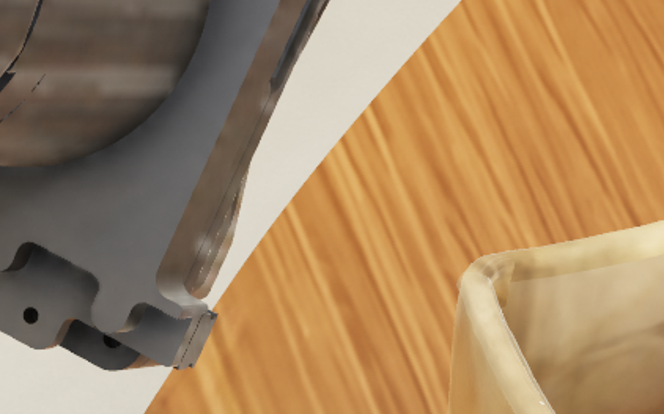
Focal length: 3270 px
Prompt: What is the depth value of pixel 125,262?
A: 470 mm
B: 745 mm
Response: A

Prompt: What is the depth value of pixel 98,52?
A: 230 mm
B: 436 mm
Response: B

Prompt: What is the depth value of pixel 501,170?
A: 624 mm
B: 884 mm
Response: B

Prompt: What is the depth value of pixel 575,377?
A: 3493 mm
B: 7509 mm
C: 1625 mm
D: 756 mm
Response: D

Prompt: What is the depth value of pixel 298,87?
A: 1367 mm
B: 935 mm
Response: A

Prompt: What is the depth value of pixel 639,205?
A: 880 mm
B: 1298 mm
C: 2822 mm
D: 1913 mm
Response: A

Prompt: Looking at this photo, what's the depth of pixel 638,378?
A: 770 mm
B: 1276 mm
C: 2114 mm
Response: A

